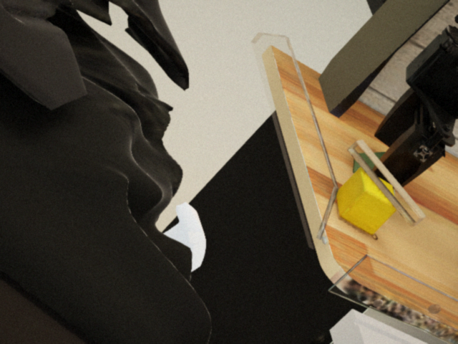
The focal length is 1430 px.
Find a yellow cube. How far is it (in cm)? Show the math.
Pixel: (355, 196)
Opposite edges: (343, 184), (382, 224)
Size in pixels = √((382 − 343)² + (224 − 184)²) = 56 px
Actual size ≈ 3.8 cm
Distance = focal length × actual size / size in pixels = 1430 × 3.8 / 56 = 97.0 cm
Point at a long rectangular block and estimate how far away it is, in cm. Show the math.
Pixel: (374, 160)
Opposite edges: (353, 143), (419, 222)
Size in pixels = √((419 − 353)² + (222 − 143)²) = 103 px
Actual size ≈ 7.4 cm
Distance = focal length × actual size / size in pixels = 1430 × 7.4 / 103 = 102.7 cm
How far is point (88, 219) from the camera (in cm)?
80.5
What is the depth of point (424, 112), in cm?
103.3
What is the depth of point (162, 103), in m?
0.913
